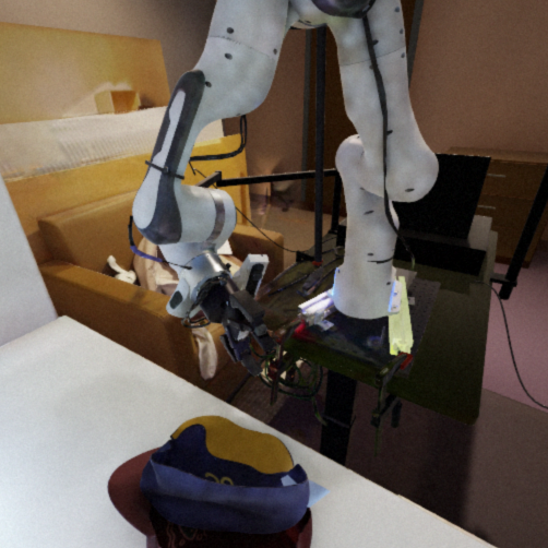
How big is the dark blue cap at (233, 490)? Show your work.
Physical size ≈ 17.6 cm
Endpoints: (175, 431), (274, 532)
Apparent size = sqrt((274 - 175)^2 + (532 - 431)^2) = 141 px
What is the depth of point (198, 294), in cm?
60.7
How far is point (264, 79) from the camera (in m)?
0.516
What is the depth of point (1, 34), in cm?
131.8
